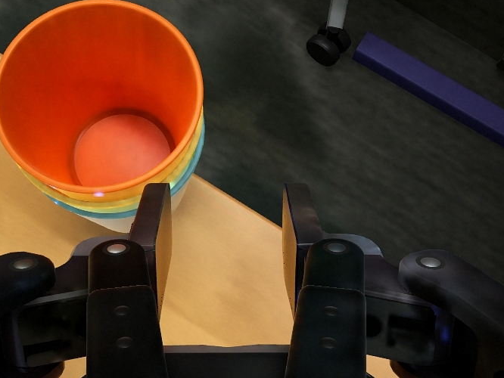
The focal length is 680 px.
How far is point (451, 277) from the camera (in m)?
0.131
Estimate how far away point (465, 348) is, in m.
0.136
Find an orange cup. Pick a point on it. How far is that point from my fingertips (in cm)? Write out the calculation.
Where the fingertips would meet: at (226, 215), depth ≈ 18.9 cm
Orange cup: at (105, 127), depth ≈ 32.9 cm
Forward = object depth − fingertip depth = 32.9 − 18.9 = 14.0 cm
Right of the fingertips ≈ -5.9 cm
Down from the fingertips ≈ -3.1 cm
Distance = √(forward² + right² + down²) = √(14.0² + (-5.9)² + (-3.1)²) = 15.5 cm
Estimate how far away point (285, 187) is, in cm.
17.8
